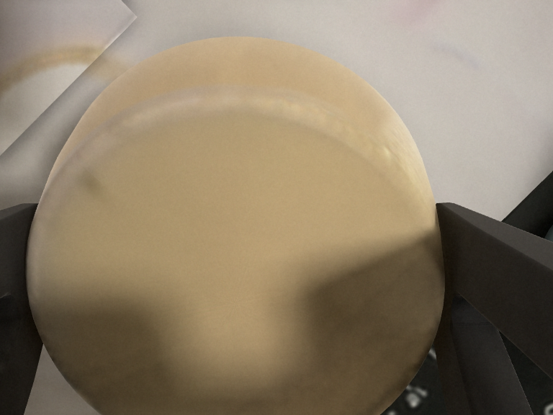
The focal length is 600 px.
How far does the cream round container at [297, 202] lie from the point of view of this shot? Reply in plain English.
Looking through the camera, the cream round container at [297, 202] is about 7.4 cm away.
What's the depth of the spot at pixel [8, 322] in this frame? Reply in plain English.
The photo places the spot at pixel [8, 322] at a depth of 8.0 cm.
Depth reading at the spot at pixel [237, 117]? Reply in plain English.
The spot at pixel [237, 117] lies at roughly 7.0 cm from the camera.
